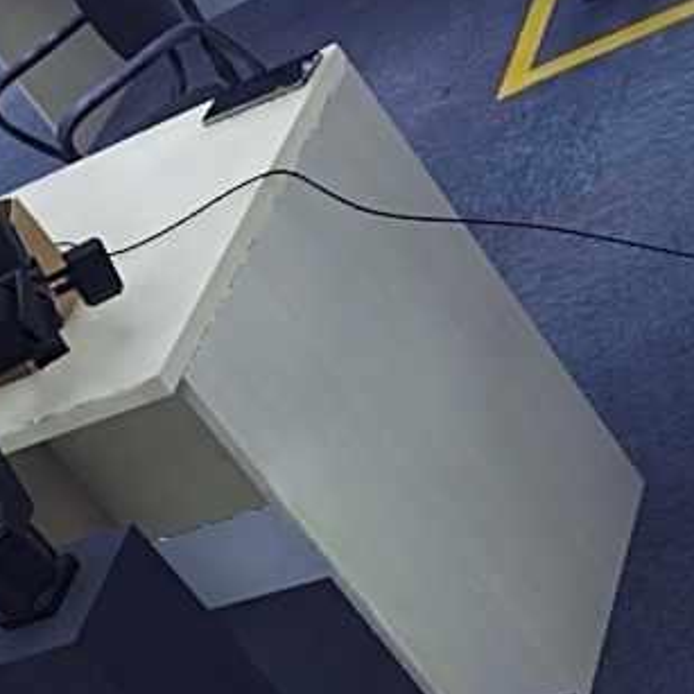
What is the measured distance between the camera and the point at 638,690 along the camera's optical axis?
2359 millimetres

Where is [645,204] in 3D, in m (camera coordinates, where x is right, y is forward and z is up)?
(0.477, 3.252, 0.228)

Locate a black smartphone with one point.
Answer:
(229,105)

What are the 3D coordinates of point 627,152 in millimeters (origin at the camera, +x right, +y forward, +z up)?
(473, 3429, 328)

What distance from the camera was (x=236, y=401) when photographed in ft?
6.613

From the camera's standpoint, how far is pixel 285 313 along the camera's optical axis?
2.126 m

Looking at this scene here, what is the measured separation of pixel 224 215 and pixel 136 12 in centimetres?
120.2

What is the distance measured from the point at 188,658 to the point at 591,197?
180.4 centimetres

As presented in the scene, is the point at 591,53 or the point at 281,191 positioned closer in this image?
the point at 281,191

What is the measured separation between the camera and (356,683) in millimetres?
2701

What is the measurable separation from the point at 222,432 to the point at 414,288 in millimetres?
431

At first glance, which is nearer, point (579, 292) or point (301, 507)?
point (301, 507)

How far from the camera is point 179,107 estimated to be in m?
3.432

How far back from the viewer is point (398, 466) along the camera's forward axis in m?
2.214

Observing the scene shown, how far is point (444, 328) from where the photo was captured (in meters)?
2.371

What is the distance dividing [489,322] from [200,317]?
549 mm

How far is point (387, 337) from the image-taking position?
7.443 ft

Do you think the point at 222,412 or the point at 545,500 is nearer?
the point at 222,412
